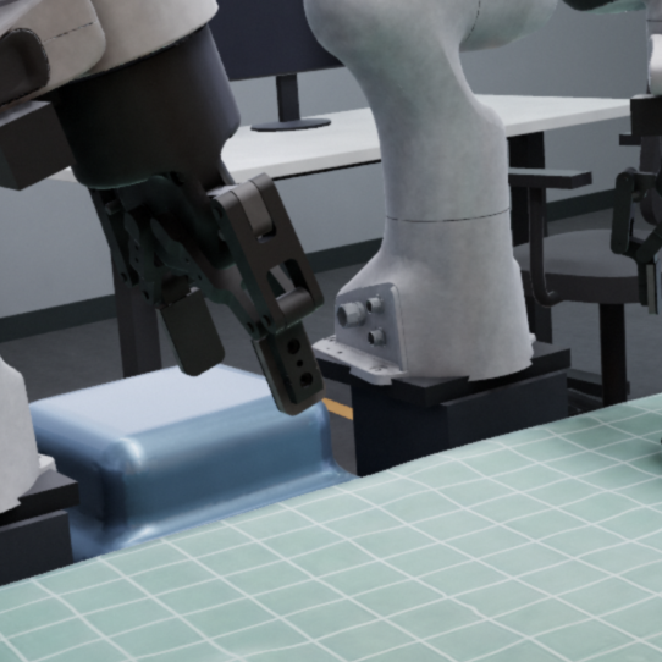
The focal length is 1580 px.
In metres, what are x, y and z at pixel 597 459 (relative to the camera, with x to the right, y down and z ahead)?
(0.197, 0.095, 1.172)

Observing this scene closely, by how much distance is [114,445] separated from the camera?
1249 mm

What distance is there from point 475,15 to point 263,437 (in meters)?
0.398

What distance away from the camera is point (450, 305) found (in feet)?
4.511

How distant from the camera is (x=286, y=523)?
108.4cm

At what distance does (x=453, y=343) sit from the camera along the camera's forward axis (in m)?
1.378

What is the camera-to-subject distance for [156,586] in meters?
0.991

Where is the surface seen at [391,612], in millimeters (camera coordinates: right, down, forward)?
(36, 166, 933)

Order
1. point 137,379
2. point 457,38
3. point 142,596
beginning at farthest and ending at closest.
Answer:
point 137,379 → point 457,38 → point 142,596

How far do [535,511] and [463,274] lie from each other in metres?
0.340

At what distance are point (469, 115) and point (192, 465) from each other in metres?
0.378

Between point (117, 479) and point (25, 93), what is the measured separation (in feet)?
2.213

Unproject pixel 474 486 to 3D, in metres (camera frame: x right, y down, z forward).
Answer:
(0.102, 0.111, 1.130)

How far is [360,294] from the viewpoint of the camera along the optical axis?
4.745 ft

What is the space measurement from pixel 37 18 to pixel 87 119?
4.9cm

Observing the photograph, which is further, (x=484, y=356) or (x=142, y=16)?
(x=484, y=356)

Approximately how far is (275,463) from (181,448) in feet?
0.305

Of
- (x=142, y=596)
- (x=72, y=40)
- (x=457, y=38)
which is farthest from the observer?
(x=457, y=38)

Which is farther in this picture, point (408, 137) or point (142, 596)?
point (408, 137)

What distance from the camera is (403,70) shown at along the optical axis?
4.311ft

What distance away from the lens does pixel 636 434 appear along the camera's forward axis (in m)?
1.224

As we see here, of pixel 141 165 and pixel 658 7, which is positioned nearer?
pixel 141 165

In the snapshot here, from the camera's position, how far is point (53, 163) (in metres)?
0.596
